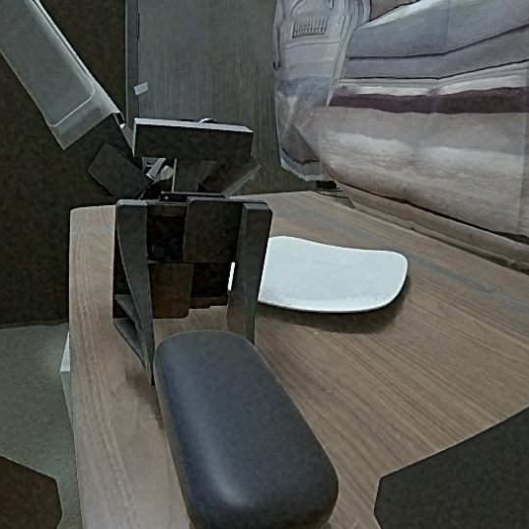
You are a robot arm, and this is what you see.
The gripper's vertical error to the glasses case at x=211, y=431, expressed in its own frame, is 3.4 centimetres down.
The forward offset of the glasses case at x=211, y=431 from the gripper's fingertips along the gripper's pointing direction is 9.6 centimetres.
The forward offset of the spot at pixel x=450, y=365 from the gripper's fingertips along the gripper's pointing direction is 23.7 centimetres.
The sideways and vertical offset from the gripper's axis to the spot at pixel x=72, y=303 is 15.6 centimetres left and 4.4 centimetres down.
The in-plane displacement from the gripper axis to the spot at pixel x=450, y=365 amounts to 20.1 centimetres right and 7.0 centimetres down.
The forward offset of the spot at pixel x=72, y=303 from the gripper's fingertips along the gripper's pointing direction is 38.5 centimetres.
